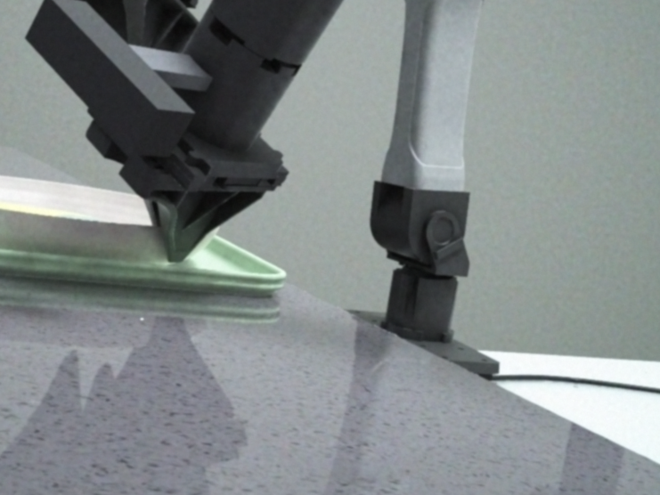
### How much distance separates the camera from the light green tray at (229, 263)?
74.0 centimeters

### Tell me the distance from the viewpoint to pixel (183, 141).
53.2 centimeters

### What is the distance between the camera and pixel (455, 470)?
35.9 centimeters

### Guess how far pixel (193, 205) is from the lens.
60.3 centimeters

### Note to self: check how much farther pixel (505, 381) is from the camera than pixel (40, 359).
56.0 centimeters

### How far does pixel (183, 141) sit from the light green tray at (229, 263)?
21.8 centimeters

